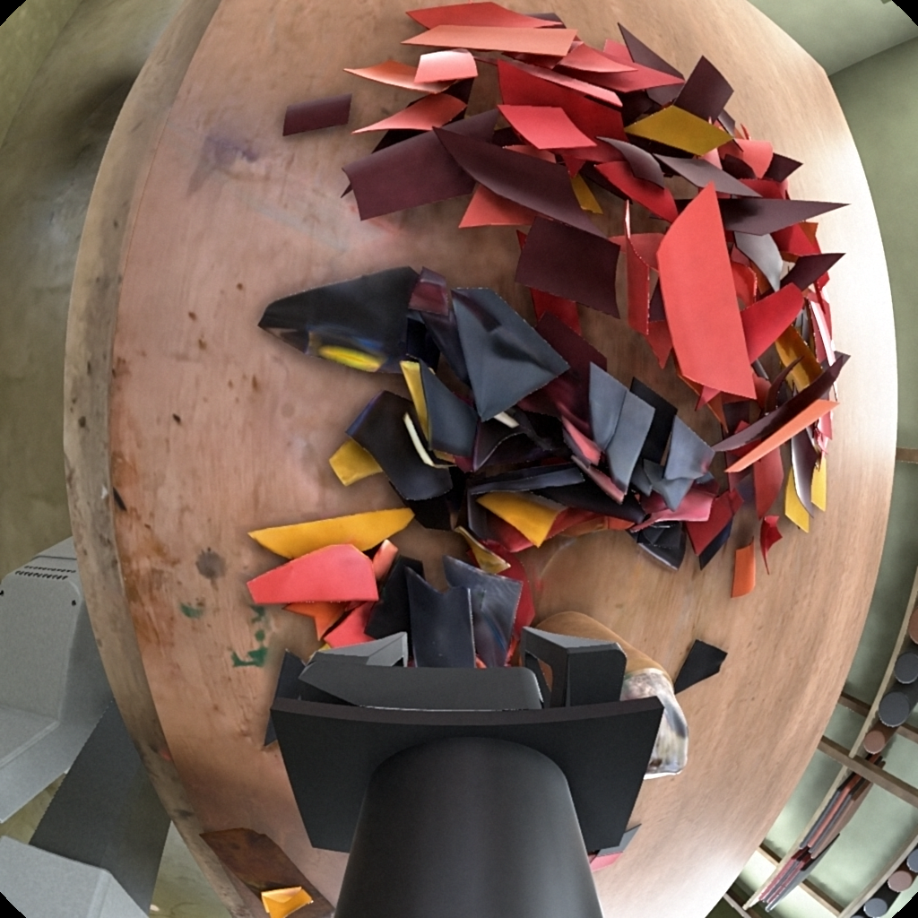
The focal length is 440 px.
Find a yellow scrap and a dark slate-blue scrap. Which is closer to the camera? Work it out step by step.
Yellow scrap: pixel (530, 514), depth ~ 23.6 cm
Dark slate-blue scrap: pixel (501, 364), depth ~ 20.9 cm
Depths: 20.9 < 23.6
Answer: dark slate-blue scrap
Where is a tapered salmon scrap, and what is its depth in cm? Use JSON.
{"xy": [340, 583], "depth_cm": 21.7}
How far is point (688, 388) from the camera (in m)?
0.28
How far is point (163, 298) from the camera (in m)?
0.18
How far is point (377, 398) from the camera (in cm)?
21.9
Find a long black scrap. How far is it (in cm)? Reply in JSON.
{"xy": [443, 629], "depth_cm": 22.4}
